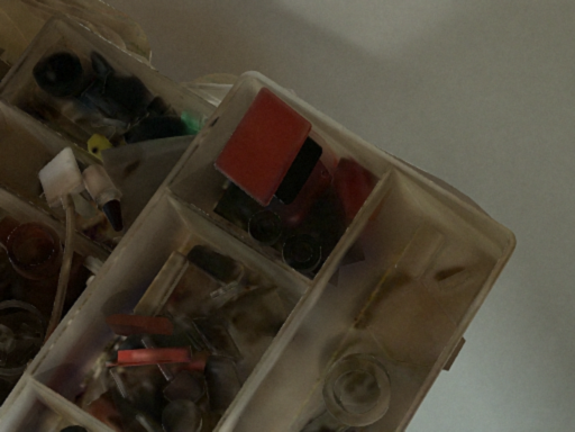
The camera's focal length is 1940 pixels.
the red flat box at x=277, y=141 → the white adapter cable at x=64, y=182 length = 12 cm
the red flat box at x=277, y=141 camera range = 89 cm
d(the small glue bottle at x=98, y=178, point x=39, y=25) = 17 cm
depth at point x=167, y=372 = 88 cm
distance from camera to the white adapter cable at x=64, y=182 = 95 cm
